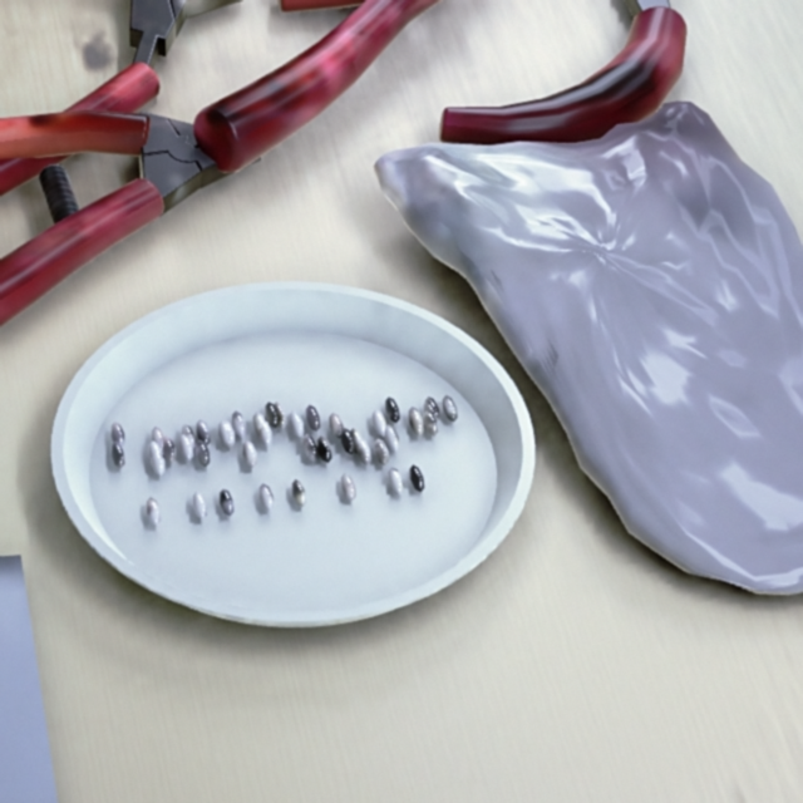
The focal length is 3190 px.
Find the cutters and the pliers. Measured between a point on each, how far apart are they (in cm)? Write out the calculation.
Cutters: pixel (346, 49), depth ≈ 89.2 cm
Pliers: pixel (38, 265), depth ≈ 83.6 cm
Offset across the image ≈ 10.2 cm
Depth offset = 89.2 − 83.6 = 5.6 cm
Distance = √(offset across the image² + depth offset²) = √(10.2² + 5.6²) = 11.6 cm
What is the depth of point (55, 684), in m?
0.748
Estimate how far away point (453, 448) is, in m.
0.806
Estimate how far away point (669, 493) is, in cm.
77.9
